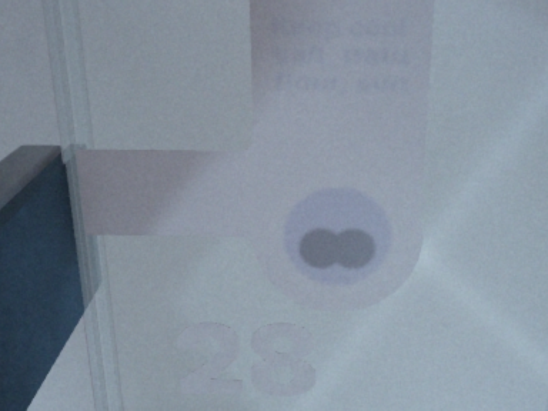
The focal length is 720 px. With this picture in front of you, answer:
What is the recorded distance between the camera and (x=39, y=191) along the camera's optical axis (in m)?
0.08

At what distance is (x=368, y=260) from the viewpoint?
3.52 inches

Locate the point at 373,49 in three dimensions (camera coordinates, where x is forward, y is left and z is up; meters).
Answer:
(0.080, -0.011, 0.017)

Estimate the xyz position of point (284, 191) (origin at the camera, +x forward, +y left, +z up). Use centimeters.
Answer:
(8.7, -0.1, 0.2)

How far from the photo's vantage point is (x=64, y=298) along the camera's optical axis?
87 mm

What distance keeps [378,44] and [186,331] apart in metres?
0.04

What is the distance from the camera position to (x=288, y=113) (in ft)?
0.27

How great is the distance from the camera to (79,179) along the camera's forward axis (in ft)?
0.29

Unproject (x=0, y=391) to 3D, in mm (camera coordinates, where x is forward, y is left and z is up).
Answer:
(70, 26, -18)

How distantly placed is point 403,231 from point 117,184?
0.114 ft

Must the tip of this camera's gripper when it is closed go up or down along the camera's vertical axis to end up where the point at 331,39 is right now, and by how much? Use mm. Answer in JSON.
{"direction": "up", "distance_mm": 20}

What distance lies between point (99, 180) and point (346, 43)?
3.3cm

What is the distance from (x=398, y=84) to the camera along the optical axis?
0.266 ft

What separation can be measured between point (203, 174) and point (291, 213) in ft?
0.04

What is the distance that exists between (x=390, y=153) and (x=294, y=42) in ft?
0.06

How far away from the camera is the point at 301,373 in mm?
96

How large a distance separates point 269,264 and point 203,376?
0.02 m

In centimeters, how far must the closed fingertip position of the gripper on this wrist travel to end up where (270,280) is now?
1.3

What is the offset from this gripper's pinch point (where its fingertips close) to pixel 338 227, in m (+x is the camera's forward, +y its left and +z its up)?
(-0.008, 0.001, -0.001)

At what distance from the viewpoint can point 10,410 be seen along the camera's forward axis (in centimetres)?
7.2

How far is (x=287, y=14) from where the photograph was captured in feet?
0.26
